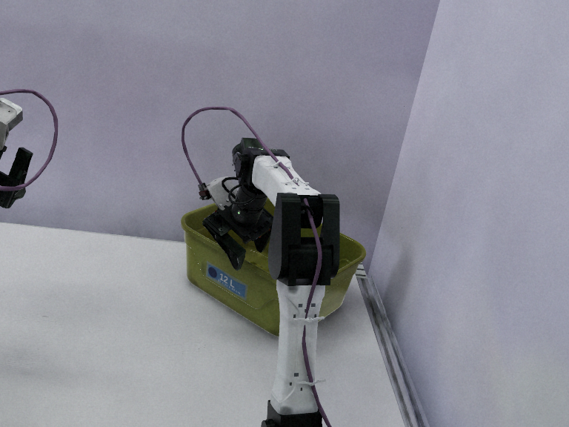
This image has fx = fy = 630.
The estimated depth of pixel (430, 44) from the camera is one hundred forty-seven centimetres.
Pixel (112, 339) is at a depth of one hundred twenty-six centimetres.
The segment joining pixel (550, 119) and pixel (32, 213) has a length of one hundred twenty-four centimetres.
